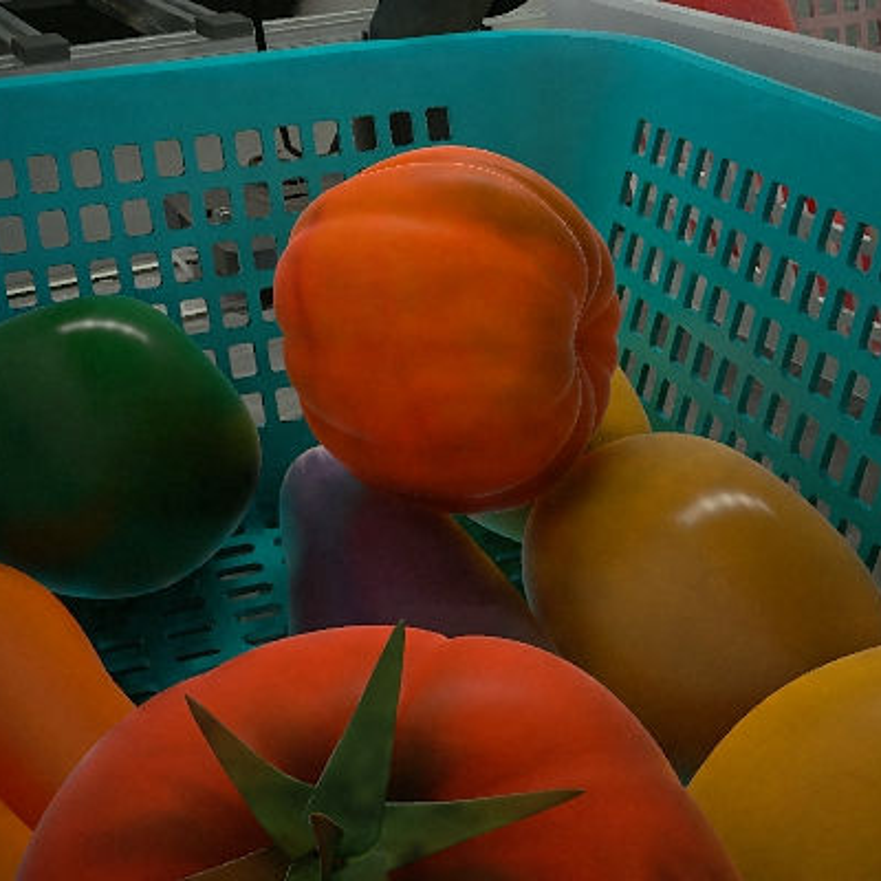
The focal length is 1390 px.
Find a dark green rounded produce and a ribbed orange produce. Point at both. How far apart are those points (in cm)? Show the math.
Dark green rounded produce: pixel (78, 426), depth ≈ 28.3 cm
Ribbed orange produce: pixel (423, 316), depth ≈ 24.4 cm
Offset in the image plane ≈ 7.4 cm
Depth offset = 28.3 - 24.4 = 3.9 cm
Straight-line distance = √(offset in the image plane² + depth offset²) = √(7.4² + 3.9²) = 8.4 cm
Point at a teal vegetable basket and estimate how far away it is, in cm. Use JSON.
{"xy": [485, 80], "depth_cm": 37.2}
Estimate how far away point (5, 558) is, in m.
0.295
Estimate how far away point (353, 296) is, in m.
0.248
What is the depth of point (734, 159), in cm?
31.0
